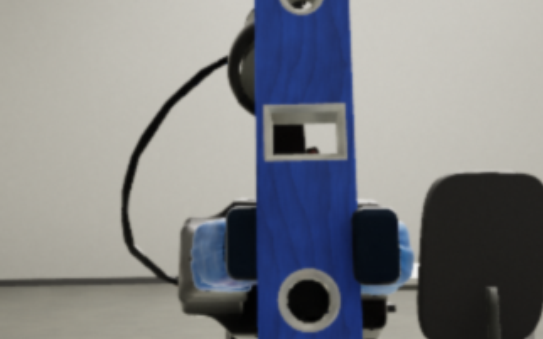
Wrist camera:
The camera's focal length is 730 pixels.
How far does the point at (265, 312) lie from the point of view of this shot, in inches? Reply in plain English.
The z-distance from the camera to the point at (265, 312) is 6.7 inches.
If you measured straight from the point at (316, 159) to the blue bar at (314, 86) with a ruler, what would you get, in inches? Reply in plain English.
Straight-line distance, the point at (316, 159) to the blue bar at (314, 86): 0.7 inches.
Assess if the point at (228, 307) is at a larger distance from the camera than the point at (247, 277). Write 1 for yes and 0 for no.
1
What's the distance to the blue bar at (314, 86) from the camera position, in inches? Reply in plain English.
From the look of it, the blue bar at (314, 86) is 7.1 inches from the camera.
